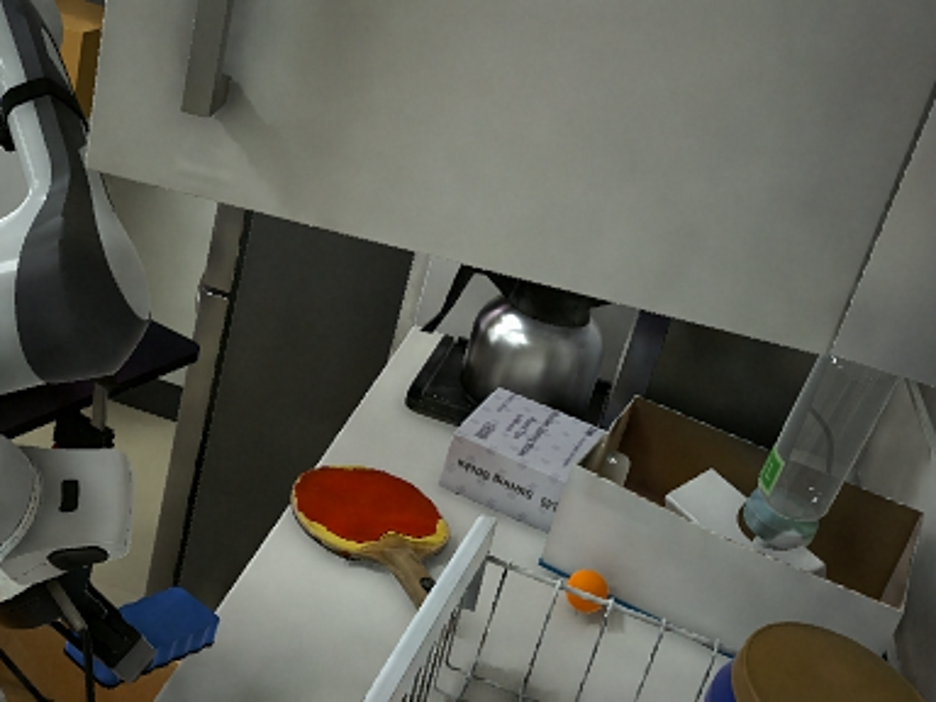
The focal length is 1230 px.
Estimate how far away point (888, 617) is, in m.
1.085
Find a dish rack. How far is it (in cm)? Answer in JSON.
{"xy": [420, 637], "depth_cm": 85.3}
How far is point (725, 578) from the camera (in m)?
1.139
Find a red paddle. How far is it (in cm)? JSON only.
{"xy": [400, 532], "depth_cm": 119.0}
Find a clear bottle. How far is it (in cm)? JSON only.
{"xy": [842, 413], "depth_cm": 107.0}
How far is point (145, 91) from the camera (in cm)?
52.9
